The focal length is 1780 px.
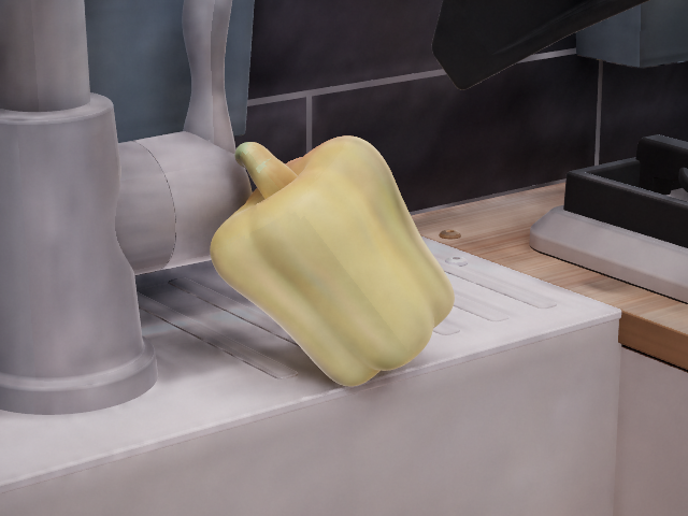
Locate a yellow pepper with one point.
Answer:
[337, 216]

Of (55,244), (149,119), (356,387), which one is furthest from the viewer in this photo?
(149,119)

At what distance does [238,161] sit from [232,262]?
30 millimetres

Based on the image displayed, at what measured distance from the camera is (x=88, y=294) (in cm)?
44.1

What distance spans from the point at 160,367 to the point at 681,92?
0.941 ft

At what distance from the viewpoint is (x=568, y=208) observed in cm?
57.3

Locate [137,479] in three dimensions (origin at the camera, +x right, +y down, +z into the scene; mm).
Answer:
(-50, 54, 429)

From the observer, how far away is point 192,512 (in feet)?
1.449

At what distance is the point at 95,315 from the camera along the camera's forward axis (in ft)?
1.454

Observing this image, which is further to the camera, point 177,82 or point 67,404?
point 177,82

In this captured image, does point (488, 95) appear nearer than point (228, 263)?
No

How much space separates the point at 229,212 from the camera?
0.464 metres

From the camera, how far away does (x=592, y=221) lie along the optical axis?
0.561m

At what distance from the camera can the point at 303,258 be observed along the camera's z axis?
433 millimetres

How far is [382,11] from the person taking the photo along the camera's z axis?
58.3 cm

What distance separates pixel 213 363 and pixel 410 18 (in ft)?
0.547

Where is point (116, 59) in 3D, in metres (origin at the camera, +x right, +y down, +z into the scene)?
(-0.062, -0.054, 0.488)

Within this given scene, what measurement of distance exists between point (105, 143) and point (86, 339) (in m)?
0.049
